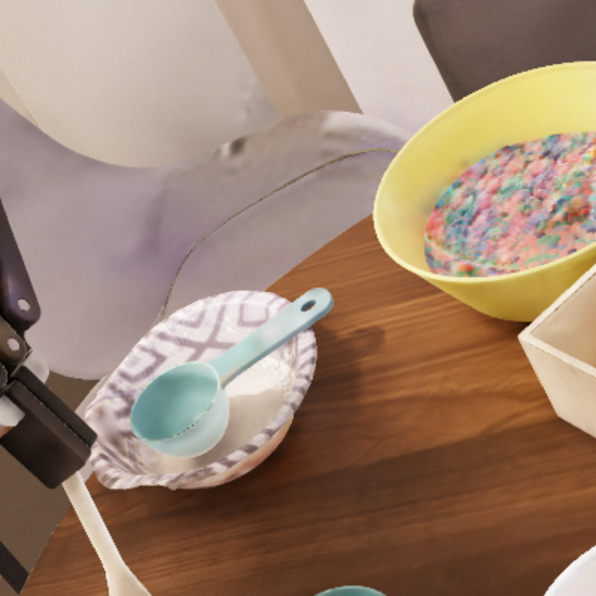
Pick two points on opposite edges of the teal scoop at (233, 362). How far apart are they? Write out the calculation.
True size ≈ 12.2 cm
Edge pixels: (149, 446), (300, 296)
Size in the image = √((300 - 149)² + (446 - 296)²) = 213 px
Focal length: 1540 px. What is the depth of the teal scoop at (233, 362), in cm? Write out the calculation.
Distance from the camera = focal length × true size / size in the image = 1540 × 12.2 / 213 = 88.2 cm
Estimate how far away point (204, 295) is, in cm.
209.3
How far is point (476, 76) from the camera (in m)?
1.883
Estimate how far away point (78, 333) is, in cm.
214.5
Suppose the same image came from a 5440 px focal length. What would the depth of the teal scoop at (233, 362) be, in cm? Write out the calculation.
Distance from the camera = focal length × true size / size in the image = 5440 × 12.2 / 213 = 311.6 cm
